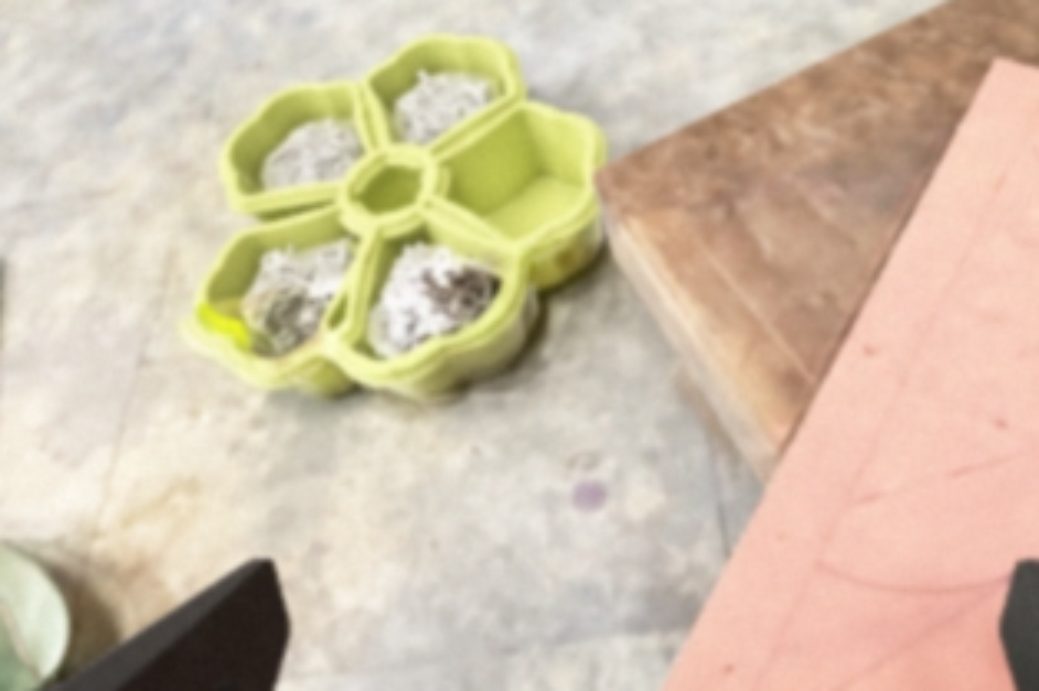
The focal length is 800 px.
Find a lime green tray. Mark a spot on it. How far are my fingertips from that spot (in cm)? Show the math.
Where the fingertips would meet: pixel (644, 593), depth ≈ 11.1 cm
Lime green tray: pixel (514, 163), depth ≈ 46.5 cm
Forward = object depth - fingertip depth = 46.5 - 11.1 = 35.4 cm
Right of the fingertips ≈ -7.3 cm
Down from the fingertips ≈ -11.2 cm
Total distance = √(forward² + right² + down²) = √(35.4² + (-7.3)² + (-11.2)²) = 37.8 cm
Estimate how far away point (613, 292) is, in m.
0.443
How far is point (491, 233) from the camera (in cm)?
40.3
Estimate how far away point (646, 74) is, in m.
0.525
